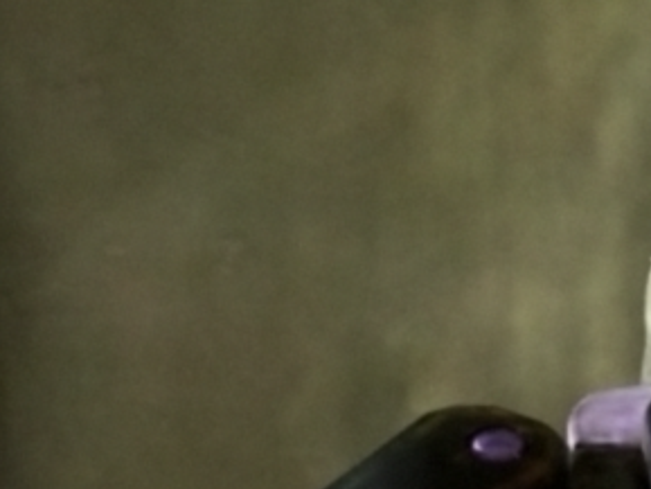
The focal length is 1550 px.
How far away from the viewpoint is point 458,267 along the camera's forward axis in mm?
176

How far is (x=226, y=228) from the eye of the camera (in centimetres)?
17.3

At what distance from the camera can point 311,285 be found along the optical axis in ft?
0.574

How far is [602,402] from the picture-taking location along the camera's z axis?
0.458 ft

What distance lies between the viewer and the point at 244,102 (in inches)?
6.69

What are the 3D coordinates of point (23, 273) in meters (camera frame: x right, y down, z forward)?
(-0.032, 0.003, 0.172)

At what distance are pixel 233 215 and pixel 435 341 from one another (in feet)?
0.090

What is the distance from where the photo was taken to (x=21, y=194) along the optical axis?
0.559 feet

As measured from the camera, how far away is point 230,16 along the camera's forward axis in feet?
0.550

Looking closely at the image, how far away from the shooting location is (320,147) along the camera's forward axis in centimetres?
17.2

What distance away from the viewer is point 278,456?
0.588 feet

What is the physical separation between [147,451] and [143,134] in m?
0.036

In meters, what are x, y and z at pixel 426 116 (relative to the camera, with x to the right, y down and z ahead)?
(0.011, -0.014, 0.172)

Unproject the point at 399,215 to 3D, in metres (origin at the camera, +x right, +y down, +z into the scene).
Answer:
(0.008, -0.003, 0.174)
